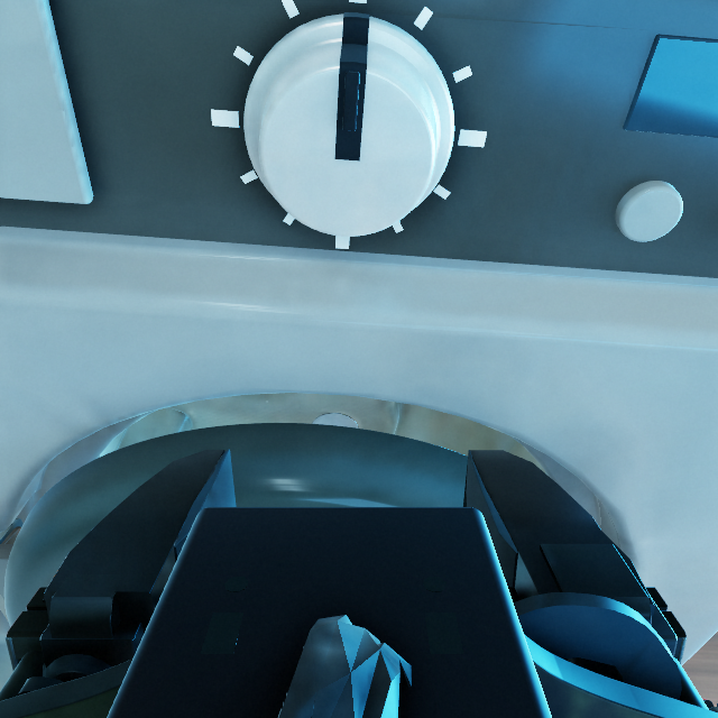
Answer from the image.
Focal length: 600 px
Would you say the washing machine dial at <351, 113> lies more than 0.07 m from where the camera is?
Answer: Yes.
What's the z-distance of the spot at pixel <128, 71> from the camera? Use m.
Answer: 0.139 m.
How far is the spot at pixel <38, 145> located from the washing machine dial at <351, 113>? Use m.
Answer: 0.079 m.
Give me the depth of the spot at pixel <533, 561>. Use m.
Answer: 0.091 m.
What is the depth value of the spot at pixel <416, 246>? Use m.
Answer: 0.168 m.
